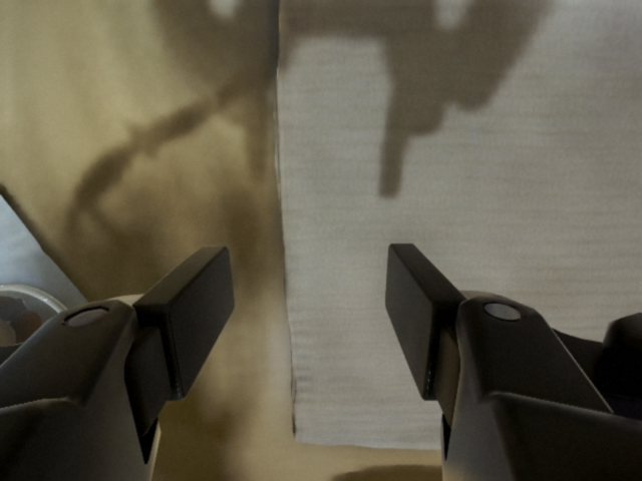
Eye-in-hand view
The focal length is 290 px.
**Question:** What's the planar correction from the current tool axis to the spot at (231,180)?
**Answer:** left by 3.5 centimeters, up by 2.4 centimeters

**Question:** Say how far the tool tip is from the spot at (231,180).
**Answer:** 6.0 centimeters

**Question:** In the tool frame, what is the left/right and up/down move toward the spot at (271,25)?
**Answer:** left by 1.5 centimeters, up by 8.2 centimeters

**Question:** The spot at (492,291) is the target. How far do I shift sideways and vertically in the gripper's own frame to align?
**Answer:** right by 8.1 centimeters, down by 2.4 centimeters

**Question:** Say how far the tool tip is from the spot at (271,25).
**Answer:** 9.4 centimeters

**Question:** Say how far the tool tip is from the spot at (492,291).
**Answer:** 9.1 centimeters

